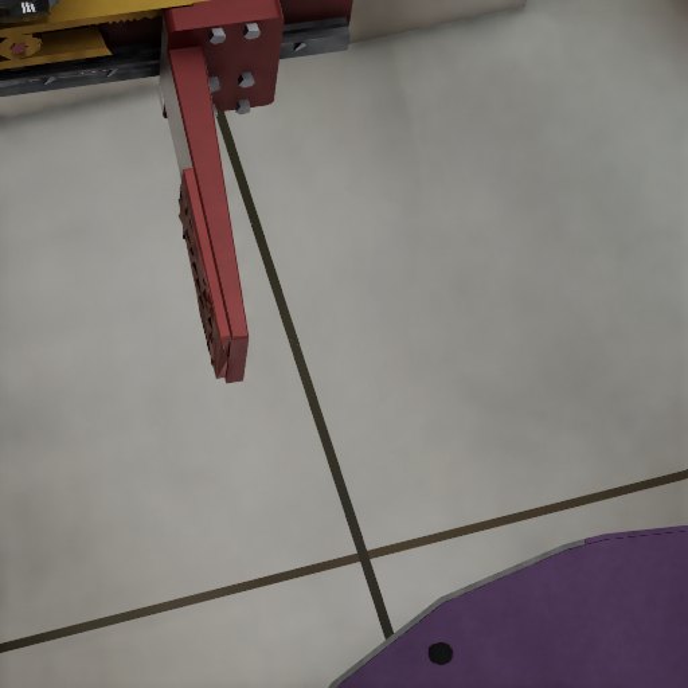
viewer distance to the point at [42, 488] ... 1.74 m.
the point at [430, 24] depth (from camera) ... 1.91 m.
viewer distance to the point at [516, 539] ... 1.75 m.
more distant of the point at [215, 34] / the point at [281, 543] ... The point at [281, 543].
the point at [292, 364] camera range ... 1.79 m.
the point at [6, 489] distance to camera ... 1.74 m.
